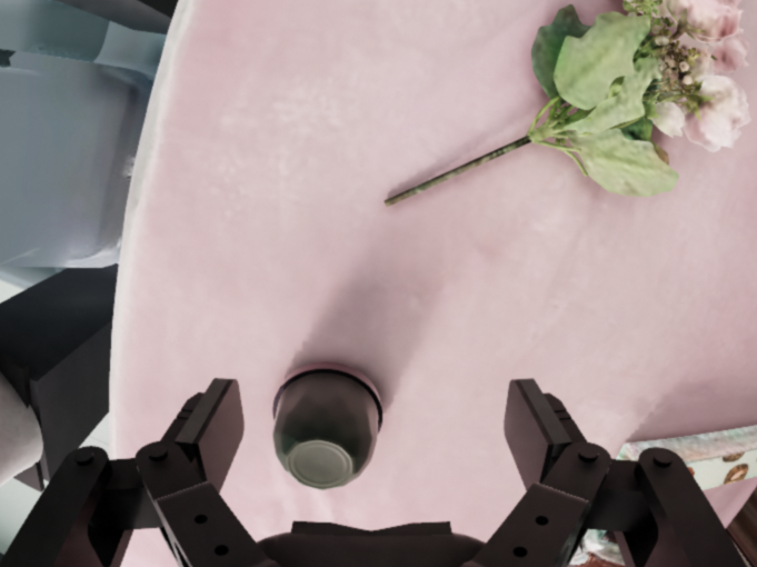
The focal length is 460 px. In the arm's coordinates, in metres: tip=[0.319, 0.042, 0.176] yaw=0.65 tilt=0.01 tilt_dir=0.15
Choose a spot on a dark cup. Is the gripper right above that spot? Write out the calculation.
Dark cup: pixel (338, 426)
Where the gripper would land: (372, 258)
Error right in the picture ≈ -0.022 m
Error up in the picture ≈ -0.093 m
Picture right, in the arm's axes = (cos(yaw), sin(yaw)) = (cos(0.65), sin(0.65)) = (0.796, 0.605)
Picture up, in the arm's axes = (-sin(yaw), cos(yaw)) = (-0.605, 0.796)
Move = error right * picture right + error up * picture up = -0.022 * (0.796, 0.605) + (-0.093) * (-0.605, 0.796) = (0.039, -0.087) m
New position = tip + move = (0.319, 0.042) + (0.039, -0.087) = (0.358, -0.045) m
Distance to move = sqrt(0.039^2 + (-0.087)^2) = 0.095 m
Lined up (within 0.02 m)? 0.095 >= 0.02, so no
